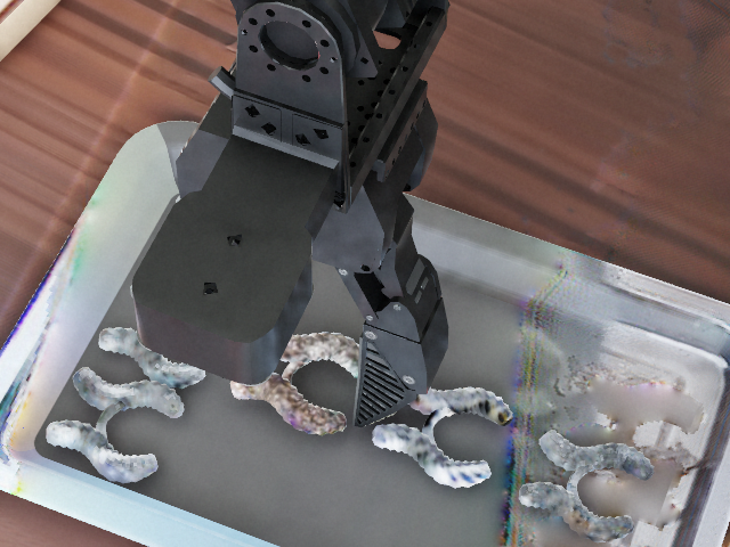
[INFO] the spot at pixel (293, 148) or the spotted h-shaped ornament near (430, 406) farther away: the spotted h-shaped ornament near (430, 406)
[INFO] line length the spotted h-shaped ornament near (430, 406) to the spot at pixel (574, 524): 79 millimeters
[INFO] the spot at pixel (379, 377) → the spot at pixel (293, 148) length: 183 millimeters
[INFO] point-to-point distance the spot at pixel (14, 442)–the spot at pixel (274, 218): 245 millimeters
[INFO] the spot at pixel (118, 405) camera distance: 889 millimeters
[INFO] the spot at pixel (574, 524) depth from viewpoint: 869 millimeters
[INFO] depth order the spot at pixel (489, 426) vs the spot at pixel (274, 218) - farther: the spot at pixel (489, 426)
